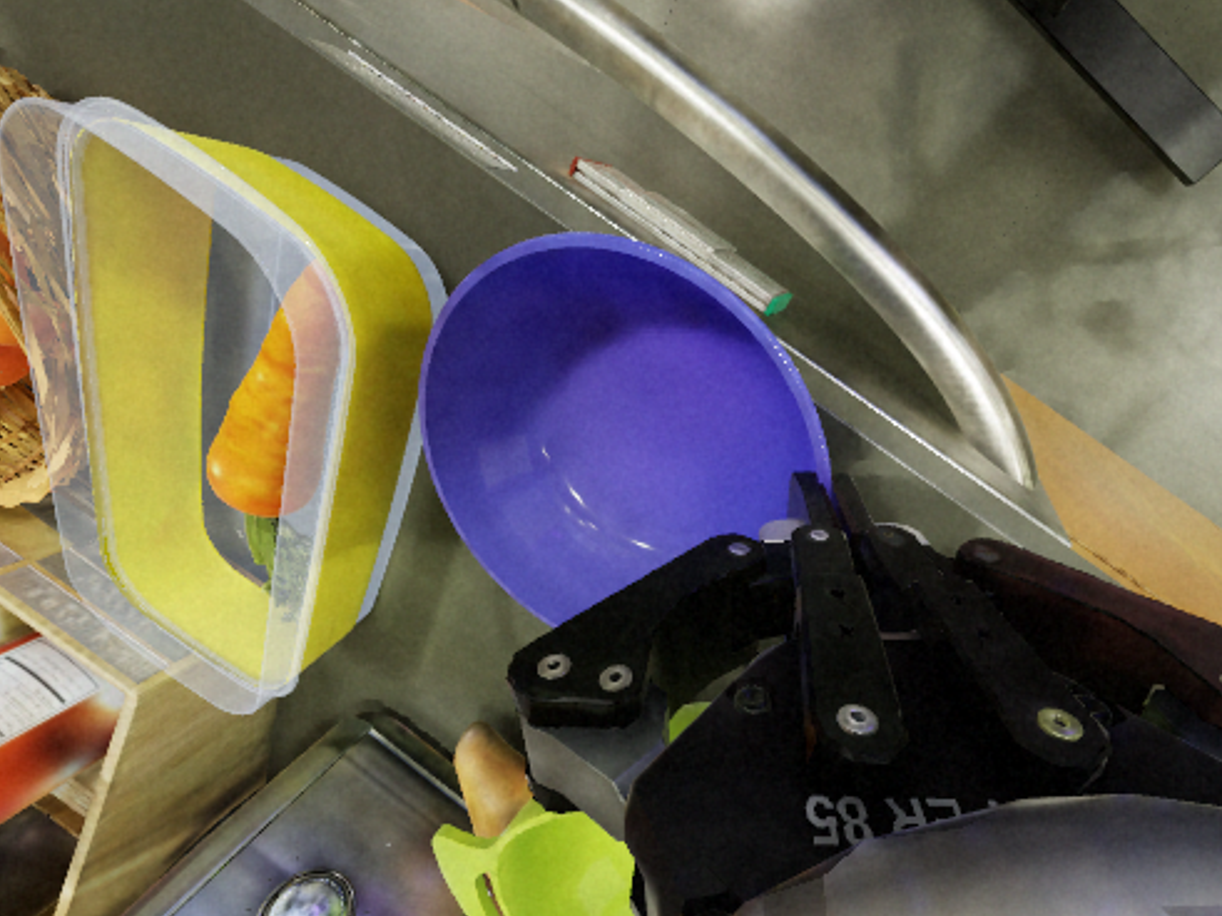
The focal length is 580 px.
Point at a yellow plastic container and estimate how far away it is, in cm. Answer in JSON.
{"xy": [128, 217], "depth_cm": 20.0}
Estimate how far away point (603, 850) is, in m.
0.284
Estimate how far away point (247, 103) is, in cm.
21.6
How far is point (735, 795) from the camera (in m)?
0.071
